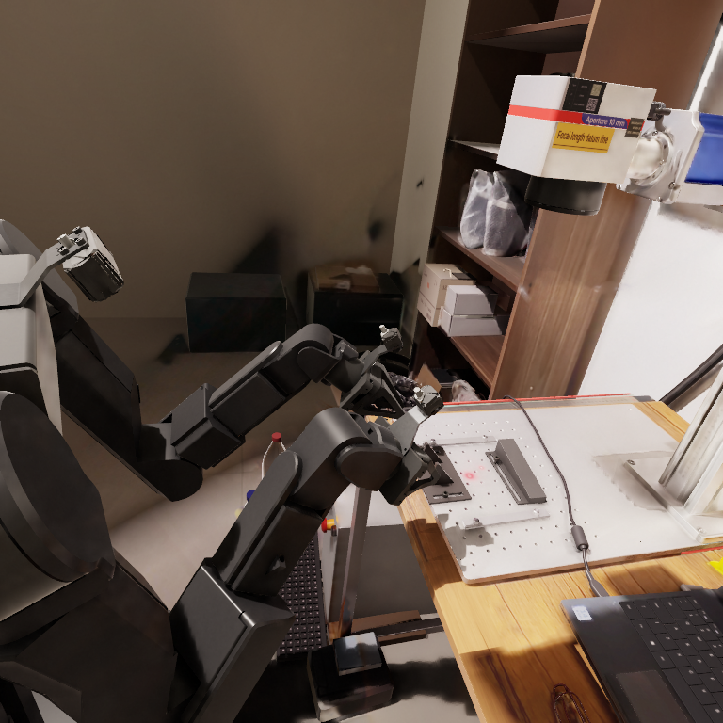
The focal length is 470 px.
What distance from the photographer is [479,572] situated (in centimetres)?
62.4

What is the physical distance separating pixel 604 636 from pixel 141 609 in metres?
0.515

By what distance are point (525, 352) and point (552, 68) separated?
92.7cm

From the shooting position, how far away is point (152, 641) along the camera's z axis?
1.268 feet

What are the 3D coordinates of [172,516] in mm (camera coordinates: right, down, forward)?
(-649, 532, 1632)

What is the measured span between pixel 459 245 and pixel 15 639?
144.8cm

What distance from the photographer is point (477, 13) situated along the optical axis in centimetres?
141.5

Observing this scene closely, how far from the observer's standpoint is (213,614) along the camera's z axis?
0.486 m

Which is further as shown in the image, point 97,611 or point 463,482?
point 463,482

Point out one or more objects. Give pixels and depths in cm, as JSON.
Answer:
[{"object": "black angle bracket", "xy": [515, 471], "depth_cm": 77.6}, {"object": "black usb cable", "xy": [597, 589], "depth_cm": 62.0}, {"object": "silver metal strip", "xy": [504, 518], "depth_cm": 70.6}, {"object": "eyeglasses", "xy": [565, 708], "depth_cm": 49.4}, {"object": "perforated plate", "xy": [527, 556], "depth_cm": 65.5}]

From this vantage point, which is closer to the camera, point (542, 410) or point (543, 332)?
point (542, 410)

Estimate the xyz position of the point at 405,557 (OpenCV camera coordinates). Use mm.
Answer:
(117, 523, 1265)

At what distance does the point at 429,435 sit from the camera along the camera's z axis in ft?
2.844

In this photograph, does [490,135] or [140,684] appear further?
[490,135]

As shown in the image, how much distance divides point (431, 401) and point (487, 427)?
38.7 centimetres

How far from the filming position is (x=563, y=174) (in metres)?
0.524

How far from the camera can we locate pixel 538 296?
1223mm

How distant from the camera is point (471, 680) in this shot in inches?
20.37
